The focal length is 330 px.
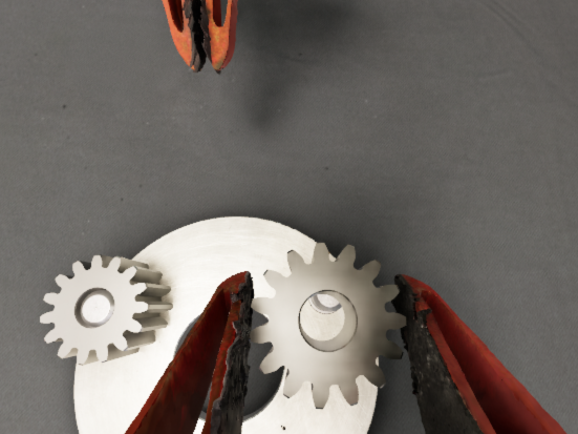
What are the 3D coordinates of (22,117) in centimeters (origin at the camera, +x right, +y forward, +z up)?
(-15.0, 19.8, 5.7)

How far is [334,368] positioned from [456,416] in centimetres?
3.2

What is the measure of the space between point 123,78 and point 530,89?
24.4 centimetres

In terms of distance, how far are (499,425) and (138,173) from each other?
0.19 metres

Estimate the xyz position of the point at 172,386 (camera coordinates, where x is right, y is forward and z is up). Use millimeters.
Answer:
(-21, 62, -31)

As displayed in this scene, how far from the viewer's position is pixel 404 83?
19.4 cm

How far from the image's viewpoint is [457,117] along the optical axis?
186 millimetres

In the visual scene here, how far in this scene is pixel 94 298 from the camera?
0.14 m

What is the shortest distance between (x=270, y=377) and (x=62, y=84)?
202 millimetres

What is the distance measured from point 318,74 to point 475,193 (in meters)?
0.12

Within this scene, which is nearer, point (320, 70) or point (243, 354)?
point (243, 354)

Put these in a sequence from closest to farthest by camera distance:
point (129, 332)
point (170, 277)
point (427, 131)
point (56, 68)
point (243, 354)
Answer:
point (243, 354) → point (129, 332) → point (170, 277) → point (427, 131) → point (56, 68)

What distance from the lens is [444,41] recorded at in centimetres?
20.0

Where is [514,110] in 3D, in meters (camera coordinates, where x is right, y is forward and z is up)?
(0.134, 0.186, 0.063)

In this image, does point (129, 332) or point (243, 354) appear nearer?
point (243, 354)

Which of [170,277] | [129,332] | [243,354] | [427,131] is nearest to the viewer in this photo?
[243,354]

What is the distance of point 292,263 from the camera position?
90 mm

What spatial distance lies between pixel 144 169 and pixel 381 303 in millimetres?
152

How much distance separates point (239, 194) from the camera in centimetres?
18.0

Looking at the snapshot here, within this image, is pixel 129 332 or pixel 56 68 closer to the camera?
pixel 129 332

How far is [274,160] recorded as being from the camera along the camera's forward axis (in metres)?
0.18

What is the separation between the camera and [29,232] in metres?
0.18

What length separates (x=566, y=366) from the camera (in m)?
0.15
